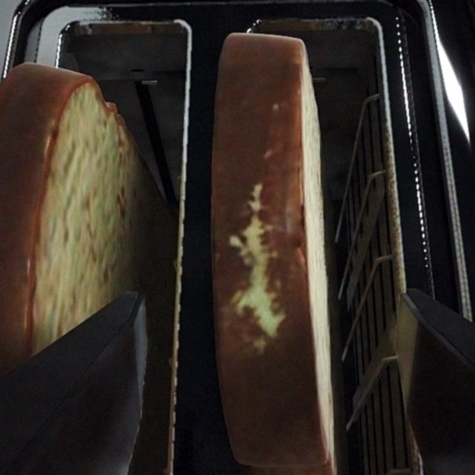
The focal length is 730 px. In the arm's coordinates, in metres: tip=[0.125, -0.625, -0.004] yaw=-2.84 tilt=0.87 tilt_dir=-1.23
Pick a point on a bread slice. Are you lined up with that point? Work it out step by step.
Bread slice: pixel (262, 179)
Where the gripper would land if lowered straight down: (270, 341)
Gap right in the image ≈ 0.000 m
Gap up in the image ≈ 0.029 m
Image right, in the arm's axes = (cos(yaw), sin(yaw)) = (cos(-2.84), sin(-2.84)) = (-0.955, -0.297)
Image up, in the arm's axes = (-sin(yaw), cos(yaw)) = (0.297, -0.955)
Move = gap right · image right + gap up · image up = 0.000 · (-0.955, -0.297) + 0.029 · (0.297, -0.955) = (0.009, -0.028) m
Goal = tip + move = (0.125, -0.625) + (0.009, -0.028) = (0.134, -0.653) m
Length of the move = √(0.009² + (-0.028)²) = 0.029 m
Lined up (within 0.02 m)? 0.029 ≥ 0.02, so no
